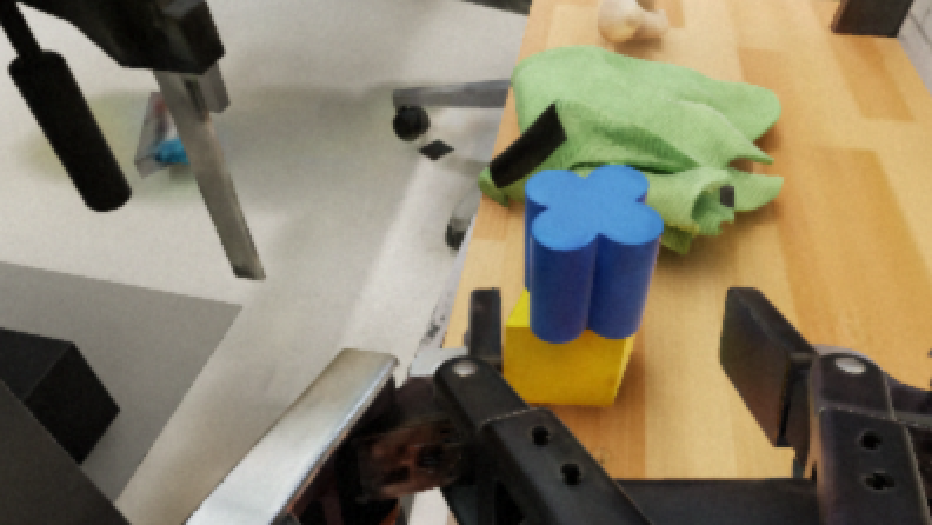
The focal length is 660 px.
Q1. Which is farther from the spot the photo was taken from, the blue block at column 589, row 281 or the green towel at column 641, row 111?
A1. The green towel

Q2. Quick one: is the blue block at column 589, row 281 under 0.019 meters wide? Return a boolean.
A2. False

